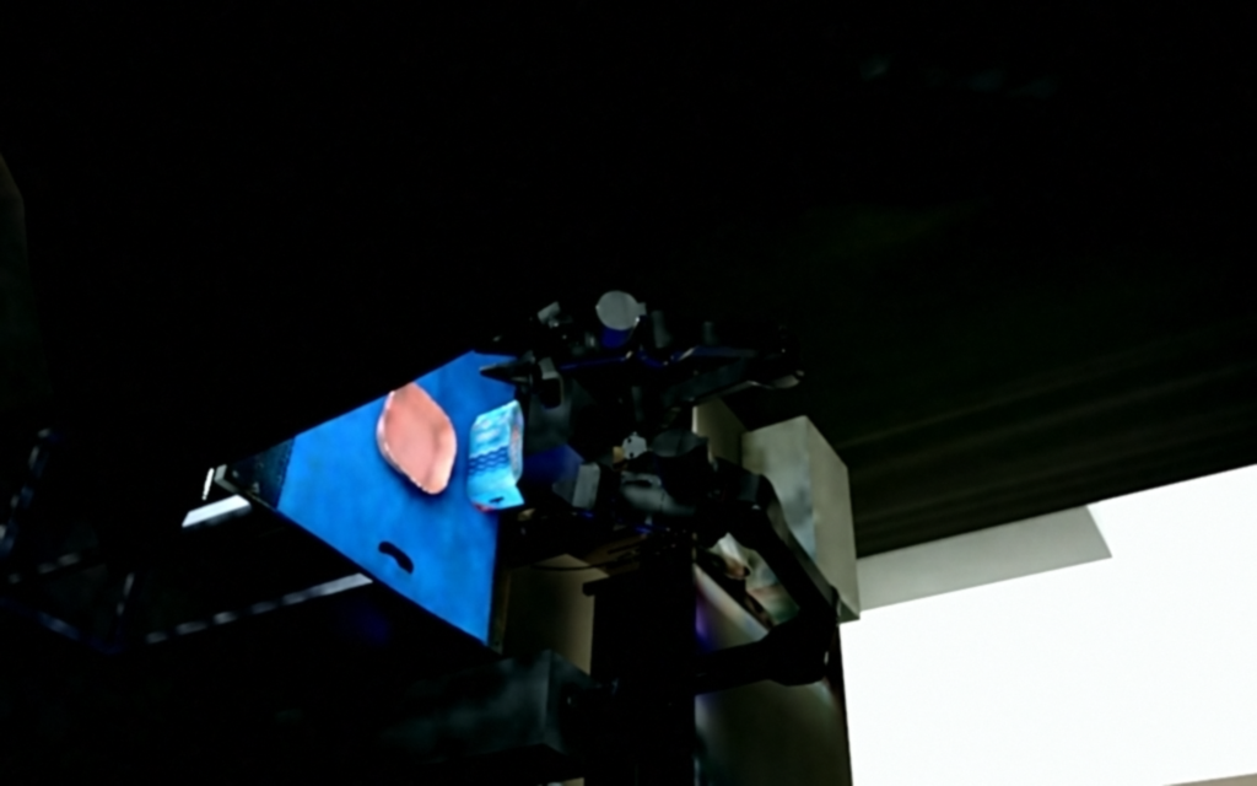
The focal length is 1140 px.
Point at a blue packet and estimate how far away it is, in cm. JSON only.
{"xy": [494, 467], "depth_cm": 156.1}
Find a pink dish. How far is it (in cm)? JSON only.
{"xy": [411, 432], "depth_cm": 149.8}
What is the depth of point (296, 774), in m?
1.780
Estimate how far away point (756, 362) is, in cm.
175.2
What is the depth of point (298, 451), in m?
1.306
